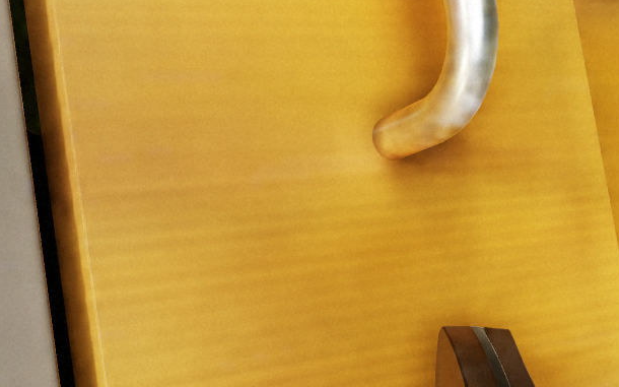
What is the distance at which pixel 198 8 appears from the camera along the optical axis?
0.530 feet

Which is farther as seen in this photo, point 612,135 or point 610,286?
point 612,135

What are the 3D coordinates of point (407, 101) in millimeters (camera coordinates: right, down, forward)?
(18, -17, 179)

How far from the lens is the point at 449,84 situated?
153mm

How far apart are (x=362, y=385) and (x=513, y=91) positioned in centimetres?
6.9

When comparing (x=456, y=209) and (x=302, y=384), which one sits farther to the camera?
(x=456, y=209)

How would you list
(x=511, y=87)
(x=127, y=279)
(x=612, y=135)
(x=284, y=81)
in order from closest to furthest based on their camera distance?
1. (x=127, y=279)
2. (x=284, y=81)
3. (x=511, y=87)
4. (x=612, y=135)

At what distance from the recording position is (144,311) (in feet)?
0.48

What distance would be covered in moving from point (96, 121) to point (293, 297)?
44 millimetres

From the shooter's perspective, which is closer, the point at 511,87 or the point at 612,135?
the point at 511,87

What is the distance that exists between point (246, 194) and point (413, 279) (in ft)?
0.12

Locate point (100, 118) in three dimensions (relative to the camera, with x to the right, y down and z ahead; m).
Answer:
(-0.033, -0.012, 0.150)

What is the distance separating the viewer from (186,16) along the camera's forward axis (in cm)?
16.0

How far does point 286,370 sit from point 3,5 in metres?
0.07

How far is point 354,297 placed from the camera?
0.17 metres

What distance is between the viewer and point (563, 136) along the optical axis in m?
0.20

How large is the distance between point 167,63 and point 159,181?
2.0cm

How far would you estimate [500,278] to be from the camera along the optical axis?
18.2cm

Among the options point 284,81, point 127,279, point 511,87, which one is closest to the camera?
point 127,279

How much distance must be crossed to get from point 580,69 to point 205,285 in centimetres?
9.9

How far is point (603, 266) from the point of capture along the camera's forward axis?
0.640ft

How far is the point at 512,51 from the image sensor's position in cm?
19.4

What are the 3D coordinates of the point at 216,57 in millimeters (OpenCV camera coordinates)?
(-16, -23, 162)
